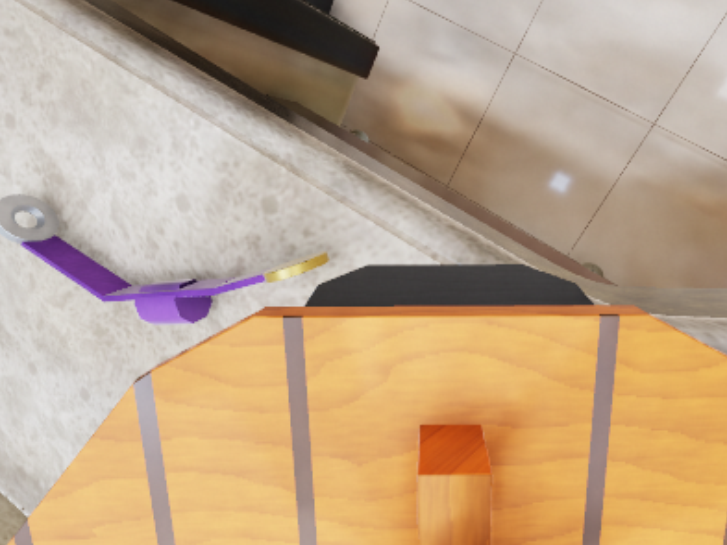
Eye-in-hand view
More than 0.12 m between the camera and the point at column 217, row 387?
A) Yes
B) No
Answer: B) No
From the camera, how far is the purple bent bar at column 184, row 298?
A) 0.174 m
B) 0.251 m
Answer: B) 0.251 m
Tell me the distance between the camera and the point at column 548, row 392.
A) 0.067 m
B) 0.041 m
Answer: A) 0.067 m
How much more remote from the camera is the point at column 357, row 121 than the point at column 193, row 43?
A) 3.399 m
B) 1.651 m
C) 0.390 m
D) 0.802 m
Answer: C) 0.390 m
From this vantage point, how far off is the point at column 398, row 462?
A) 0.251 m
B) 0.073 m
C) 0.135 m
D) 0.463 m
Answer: B) 0.073 m
